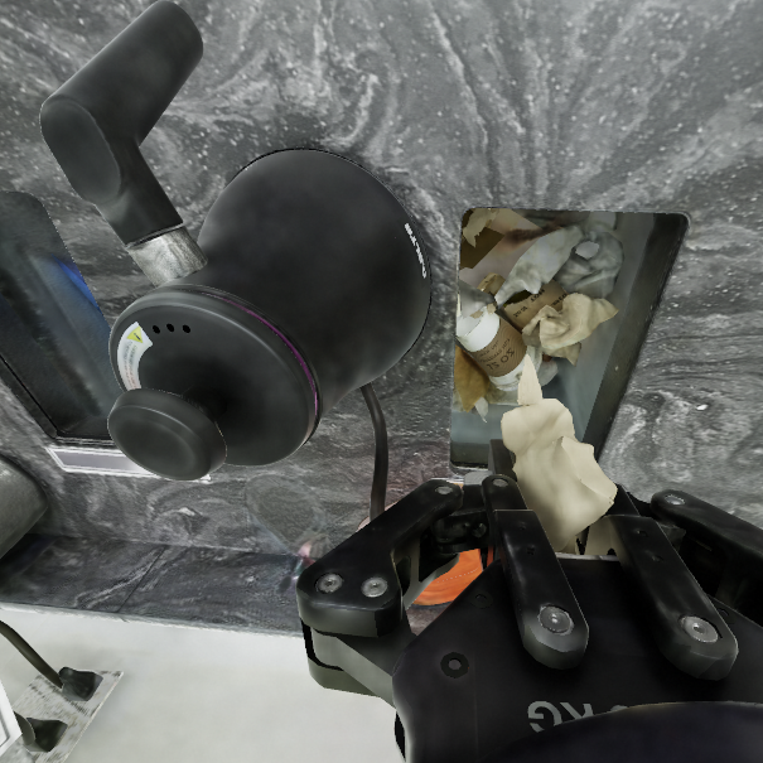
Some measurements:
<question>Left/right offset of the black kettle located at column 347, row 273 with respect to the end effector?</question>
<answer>Left: 8.7 cm</answer>
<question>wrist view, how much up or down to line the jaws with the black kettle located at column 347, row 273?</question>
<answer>Up: 7.8 cm</answer>
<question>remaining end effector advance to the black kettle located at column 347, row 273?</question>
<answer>~4.1 cm</answer>
